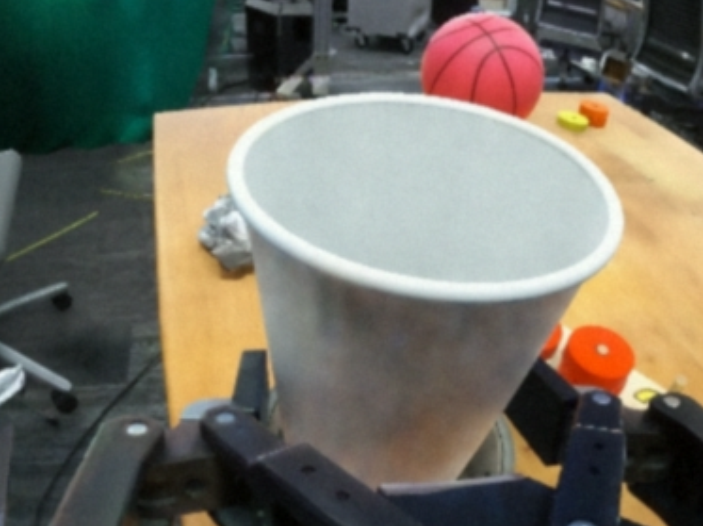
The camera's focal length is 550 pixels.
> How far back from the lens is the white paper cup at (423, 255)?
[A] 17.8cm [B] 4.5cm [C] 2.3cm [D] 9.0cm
[A] 17.8cm
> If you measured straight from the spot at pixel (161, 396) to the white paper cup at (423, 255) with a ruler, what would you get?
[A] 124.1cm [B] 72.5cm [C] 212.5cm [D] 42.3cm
[A] 124.1cm
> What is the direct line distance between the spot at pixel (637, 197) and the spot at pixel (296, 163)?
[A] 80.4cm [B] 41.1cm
[B] 41.1cm
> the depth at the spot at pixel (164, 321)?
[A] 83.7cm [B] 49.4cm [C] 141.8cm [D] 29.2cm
[D] 29.2cm
